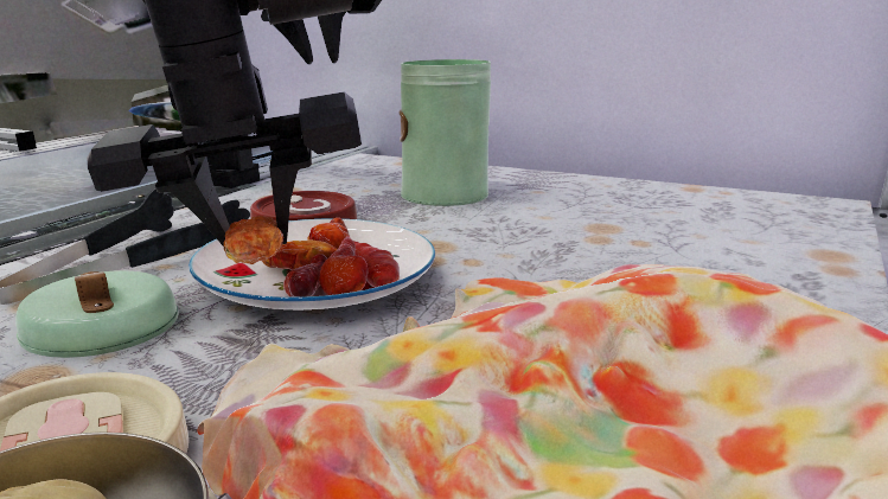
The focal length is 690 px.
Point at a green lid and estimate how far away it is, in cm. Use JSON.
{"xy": [115, 325], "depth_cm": 46.8}
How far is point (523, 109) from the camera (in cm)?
102.4
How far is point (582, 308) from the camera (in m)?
0.373
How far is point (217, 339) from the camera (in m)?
0.485
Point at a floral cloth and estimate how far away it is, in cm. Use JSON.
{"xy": [612, 443], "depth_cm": 32.3}
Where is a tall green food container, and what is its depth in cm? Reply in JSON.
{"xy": [459, 96], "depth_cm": 76.2}
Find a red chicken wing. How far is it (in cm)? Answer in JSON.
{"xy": [344, 276], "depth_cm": 51.2}
